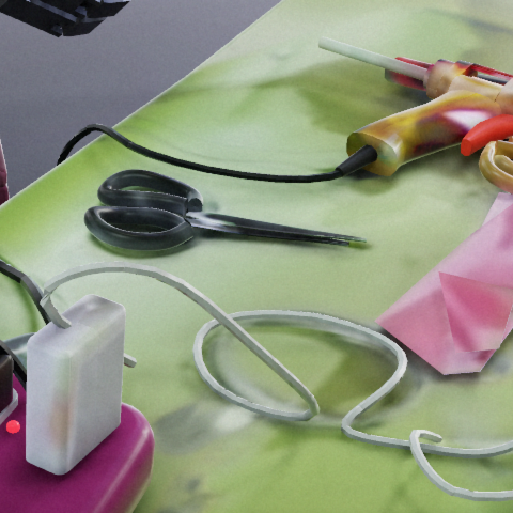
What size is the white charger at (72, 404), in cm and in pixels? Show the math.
True size ≈ 6.0 cm
Opposite edges: (69, 471), (78, 300)
Size in pixels = √((78 − 69)² + (471 − 300)²) = 171 px
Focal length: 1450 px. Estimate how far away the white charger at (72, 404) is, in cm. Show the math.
Distance = focal length × true size ÷ size in pixels = 1450 × 6.0 ÷ 171 = 50.9 cm
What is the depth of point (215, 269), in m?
0.71
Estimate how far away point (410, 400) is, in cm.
62.3
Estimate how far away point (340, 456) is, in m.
0.59
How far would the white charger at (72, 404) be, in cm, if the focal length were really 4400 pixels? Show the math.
Distance = focal length × true size ÷ size in pixels = 4400 × 6.0 ÷ 171 = 154.4 cm
